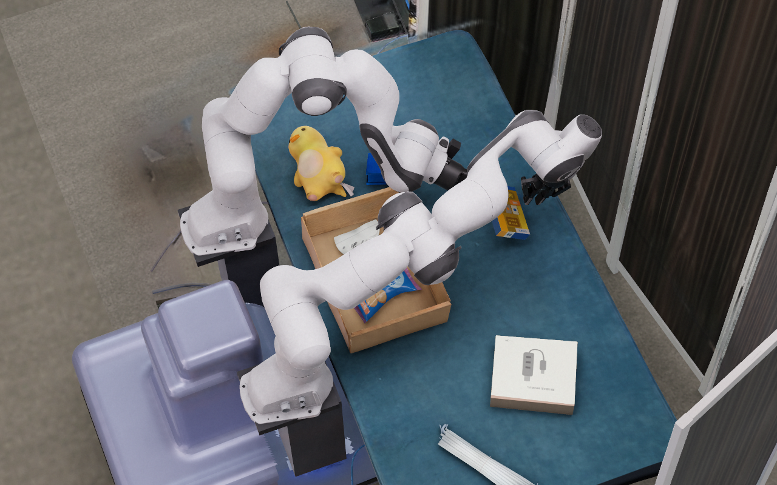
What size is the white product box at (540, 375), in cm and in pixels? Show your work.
Actual size ~ 19.8 cm
Edges: (492, 371), (575, 378)
Apparent size = sqrt((575 - 492)**2 + (378 - 371)**2) = 83 px
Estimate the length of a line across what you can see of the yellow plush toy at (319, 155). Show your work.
Actual size ~ 17.4 cm
Edges: (315, 129), (325, 194)
Apparent size = sqrt((325 - 315)**2 + (194 - 129)**2) = 66 px
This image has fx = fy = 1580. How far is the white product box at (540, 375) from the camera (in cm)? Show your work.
Distance = focal length * actual size / apparent size = 1580 * 19.8 / 83 = 376.9 cm
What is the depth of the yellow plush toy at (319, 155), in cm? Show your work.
Distance = focal length * actual size / apparent size = 1580 * 17.4 / 66 = 416.5 cm
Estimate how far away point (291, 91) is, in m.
3.61
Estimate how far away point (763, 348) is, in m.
2.73
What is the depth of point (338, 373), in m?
3.85
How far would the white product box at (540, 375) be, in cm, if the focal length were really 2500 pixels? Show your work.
Distance = focal length * actual size / apparent size = 2500 * 19.8 / 83 = 596.4 cm
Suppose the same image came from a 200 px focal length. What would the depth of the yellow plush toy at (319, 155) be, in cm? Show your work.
Distance = focal length * actual size / apparent size = 200 * 17.4 / 66 = 52.7 cm
